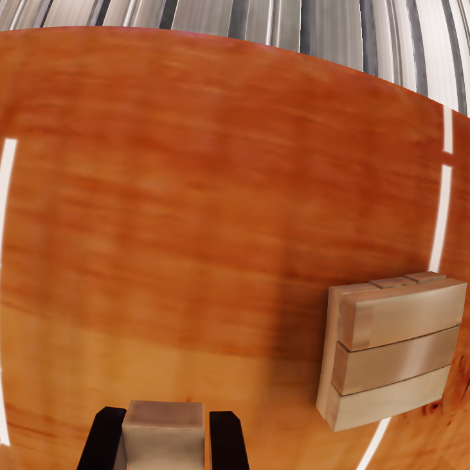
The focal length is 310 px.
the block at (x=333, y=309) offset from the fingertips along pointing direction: 5.7 cm.
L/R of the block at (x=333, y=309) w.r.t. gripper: Right.
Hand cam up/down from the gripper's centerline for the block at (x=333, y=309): Up.
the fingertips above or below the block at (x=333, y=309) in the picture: Below.
